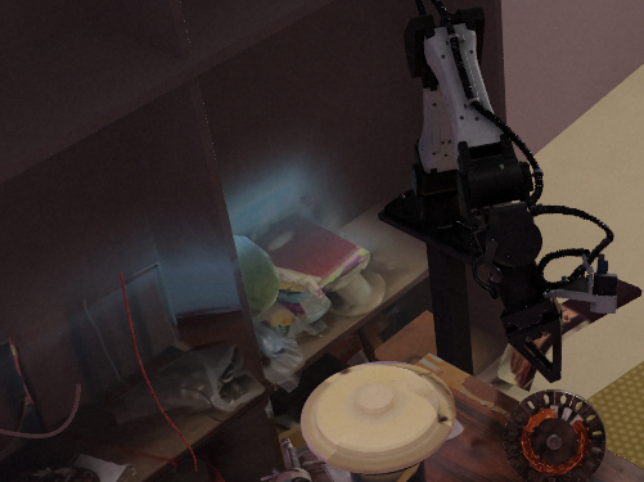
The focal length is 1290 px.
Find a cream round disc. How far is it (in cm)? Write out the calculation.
Location: (334, 422)
Edges: (301, 427), (454, 408)
Size in the image = √((454 - 301)² + (427 - 408)²) = 154 px
True size ≈ 17.5 cm
Depth = focal length · true size / size in the image = 1290 · 17.5 / 154 = 146.6 cm
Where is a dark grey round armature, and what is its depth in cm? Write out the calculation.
Location: (559, 449)
Edges: (503, 440), (606, 440)
Size in the image = 606 - 503 = 103 px
True size ≈ 12.8 cm
Depth = focal length · true size / size in the image = 1290 · 12.8 / 103 = 160.3 cm
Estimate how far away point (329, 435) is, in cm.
143.6
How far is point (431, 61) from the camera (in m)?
1.628
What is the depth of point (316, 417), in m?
1.460
